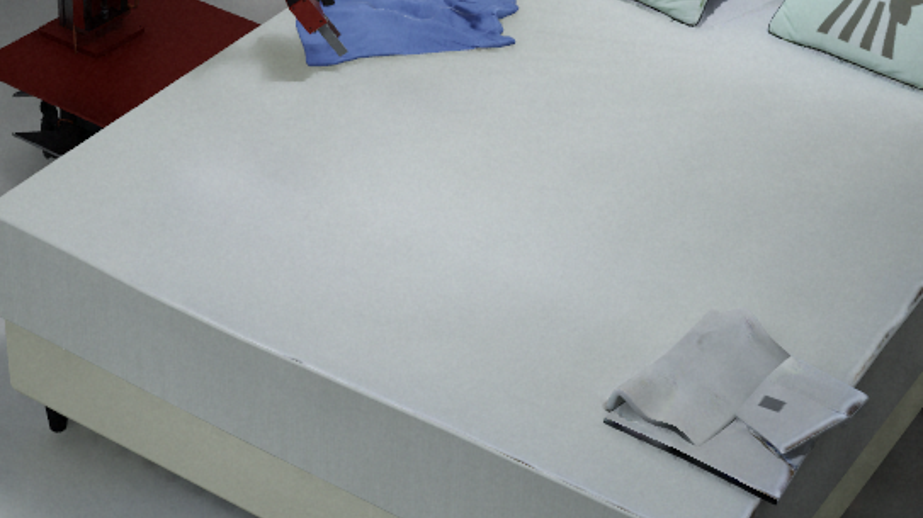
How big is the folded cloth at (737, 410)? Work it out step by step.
Physical size ≈ 28.1 cm
Endpoints: (661, 355), (805, 459)
Size in pixels = √((805 − 661)² + (459 − 355)²) = 178 px
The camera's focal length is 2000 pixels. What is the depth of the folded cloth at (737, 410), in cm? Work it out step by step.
Distance from the camera = focal length × physical size ÷ size in pixels = 2000 × 28.1 ÷ 178 = 315.7 cm
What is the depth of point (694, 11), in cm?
423.3
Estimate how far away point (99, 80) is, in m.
4.486
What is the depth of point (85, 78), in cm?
449.1
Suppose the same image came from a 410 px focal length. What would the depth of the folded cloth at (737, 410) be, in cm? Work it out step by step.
Distance from the camera = focal length × physical size ÷ size in pixels = 410 × 28.1 ÷ 178 = 64.7 cm
